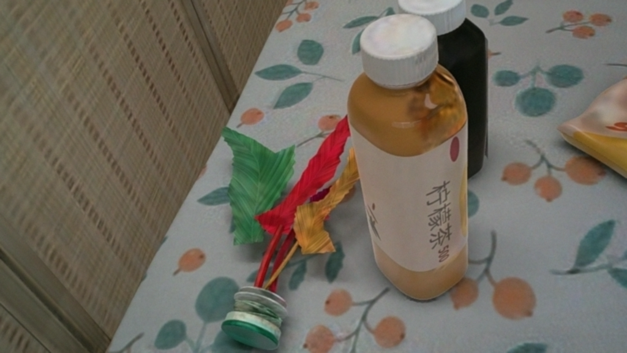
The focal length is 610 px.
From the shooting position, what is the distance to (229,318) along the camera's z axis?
0.39 metres

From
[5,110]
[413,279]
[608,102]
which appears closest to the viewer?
[413,279]

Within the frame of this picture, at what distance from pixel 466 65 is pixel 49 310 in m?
0.42

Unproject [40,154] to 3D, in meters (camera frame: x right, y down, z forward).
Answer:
(-0.246, -0.020, 0.550)

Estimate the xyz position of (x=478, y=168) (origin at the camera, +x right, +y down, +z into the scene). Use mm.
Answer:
(126, -6, 467)

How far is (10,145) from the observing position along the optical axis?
0.52m

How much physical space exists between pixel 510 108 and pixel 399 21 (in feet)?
0.82

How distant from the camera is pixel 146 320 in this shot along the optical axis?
17.50 inches

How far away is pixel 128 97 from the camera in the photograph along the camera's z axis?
70.0 centimetres

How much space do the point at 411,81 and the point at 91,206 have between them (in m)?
0.43

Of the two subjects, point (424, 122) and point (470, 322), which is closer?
point (424, 122)

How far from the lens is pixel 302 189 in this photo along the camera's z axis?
0.45 meters

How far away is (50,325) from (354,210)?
0.30 m

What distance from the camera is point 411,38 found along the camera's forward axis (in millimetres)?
289

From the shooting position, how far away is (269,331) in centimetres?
38.6

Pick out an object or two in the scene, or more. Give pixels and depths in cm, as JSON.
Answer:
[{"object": "amber tea bottle", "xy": [423, 162], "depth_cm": 31.3}, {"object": "colourful decoration", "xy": [247, 197], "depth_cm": 46.2}]

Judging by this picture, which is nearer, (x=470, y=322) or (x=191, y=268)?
(x=470, y=322)

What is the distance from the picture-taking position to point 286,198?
446 mm
